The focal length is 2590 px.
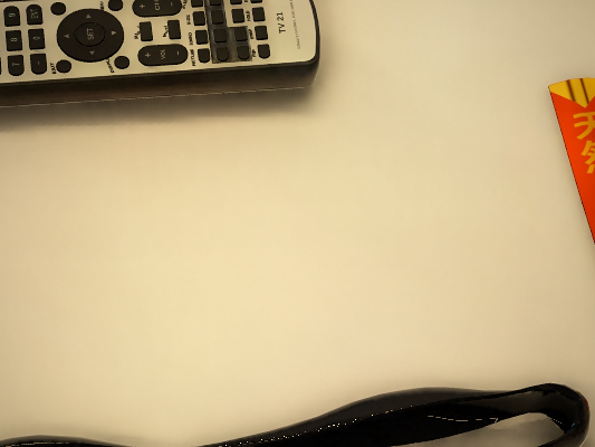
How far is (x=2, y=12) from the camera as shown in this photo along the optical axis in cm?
113.3

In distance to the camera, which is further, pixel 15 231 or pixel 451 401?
pixel 15 231

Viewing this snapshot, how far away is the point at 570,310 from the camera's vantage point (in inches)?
42.66

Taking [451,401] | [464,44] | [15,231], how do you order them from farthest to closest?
[464,44] > [15,231] > [451,401]

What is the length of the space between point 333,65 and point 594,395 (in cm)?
19.9

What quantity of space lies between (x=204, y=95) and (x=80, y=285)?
114 mm

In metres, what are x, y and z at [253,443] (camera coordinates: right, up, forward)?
(-0.017, -0.085, 1.005)

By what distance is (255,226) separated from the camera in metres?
1.10

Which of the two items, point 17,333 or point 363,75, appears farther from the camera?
point 363,75

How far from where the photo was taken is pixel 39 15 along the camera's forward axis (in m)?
1.13

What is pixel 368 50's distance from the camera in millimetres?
1159

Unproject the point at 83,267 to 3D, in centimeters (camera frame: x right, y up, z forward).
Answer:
(-9.0, -1.8, 108.2)

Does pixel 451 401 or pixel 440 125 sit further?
pixel 440 125

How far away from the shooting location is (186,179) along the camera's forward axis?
1112 mm

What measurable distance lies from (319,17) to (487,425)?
22.5cm

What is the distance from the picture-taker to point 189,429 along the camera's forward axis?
1039 millimetres

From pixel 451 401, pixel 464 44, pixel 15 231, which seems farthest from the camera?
pixel 464 44

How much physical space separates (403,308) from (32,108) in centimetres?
18.8

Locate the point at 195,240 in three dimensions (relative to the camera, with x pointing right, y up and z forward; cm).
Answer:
(-4.3, -0.7, 109.3)

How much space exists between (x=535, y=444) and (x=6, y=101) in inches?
10.77

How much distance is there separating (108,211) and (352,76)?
131 mm

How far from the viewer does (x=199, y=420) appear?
1.04 meters

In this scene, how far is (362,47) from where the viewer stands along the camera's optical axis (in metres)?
1.16
